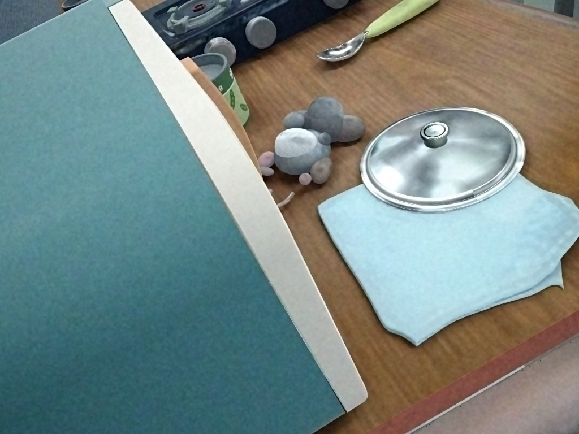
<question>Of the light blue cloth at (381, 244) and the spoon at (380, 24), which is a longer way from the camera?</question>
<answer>The spoon.</answer>
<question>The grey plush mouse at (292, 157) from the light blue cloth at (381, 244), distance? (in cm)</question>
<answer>Around 9.2 cm.</answer>
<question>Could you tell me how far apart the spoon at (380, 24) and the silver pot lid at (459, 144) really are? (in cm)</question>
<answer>Around 19.5 cm.</answer>
